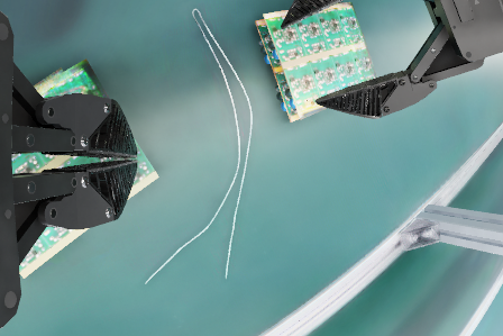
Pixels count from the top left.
1. The spot at pixel <138, 332> sits on which side of the fingers, left or right? Use a full sentence.
Relative to my fingers, the spot at pixel <138, 332> is on my left.
2. How far apart are the jaw tips and the spot at pixel <91, 320> in mm? Use a full sentence.
The gap between the jaw tips and the spot at pixel <91, 320> is about 143 millimeters.
3. For this image, determine the depth of the spot at pixel <138, 332>. Report lengths in mm. Use a full sentence.
The distance between the lens and the spot at pixel <138, 332> is 251 millimeters.
4. For the gripper to line up with the spot at pixel <138, 332>, what vertical move in the gripper's own frame is needed in mm? Use a full sentence.
In the gripper frame, the vertical correction needed to align with the spot at pixel <138, 332> is 147 millimeters down.
